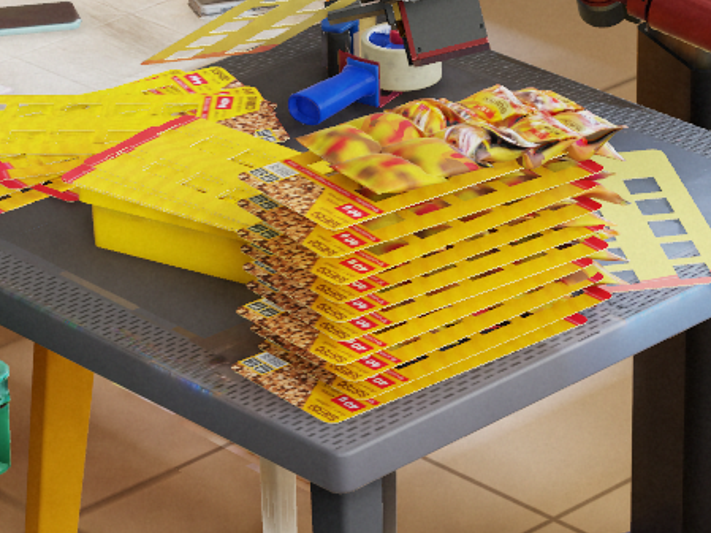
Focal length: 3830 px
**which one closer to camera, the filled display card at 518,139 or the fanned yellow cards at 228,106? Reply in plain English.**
The filled display card is closest.

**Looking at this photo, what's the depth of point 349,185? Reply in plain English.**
Looks like 12.1 feet.

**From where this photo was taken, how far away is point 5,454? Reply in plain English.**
Estimated at 12.6 feet.

